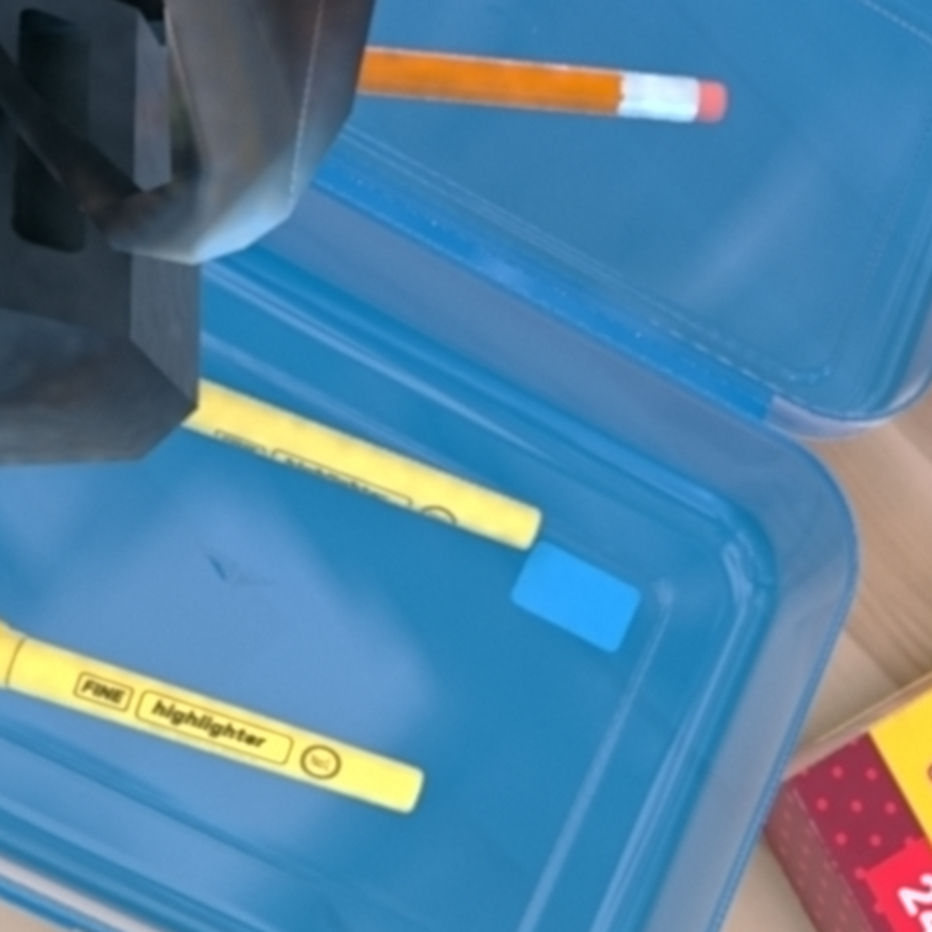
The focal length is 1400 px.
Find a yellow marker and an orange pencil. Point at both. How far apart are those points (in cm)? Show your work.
Yellow marker: pixel (71, 680), depth: about 25.6 cm
Orange pencil: pixel (679, 94), depth: about 24.1 cm
Gap across the image: about 14.9 cm
Depth gap = 25.6 - 24.1 = 1.5 cm
Distance = sqrt(gap across the image^2 + depth gap^2) = sqrt(14.9^2 + 1.5^2) = 15.0 cm
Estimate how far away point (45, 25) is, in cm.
11.6
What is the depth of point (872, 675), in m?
0.31
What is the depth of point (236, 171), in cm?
4.8
